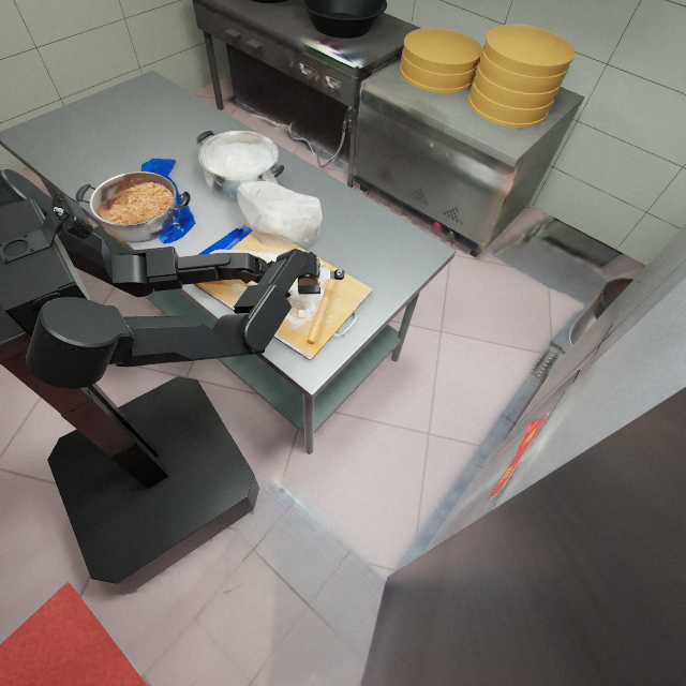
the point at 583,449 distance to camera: 2.3 ft
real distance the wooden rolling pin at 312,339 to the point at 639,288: 3.4 ft
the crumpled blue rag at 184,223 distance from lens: 5.2 ft
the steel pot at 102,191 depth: 5.1 ft
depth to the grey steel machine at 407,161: 8.2 ft
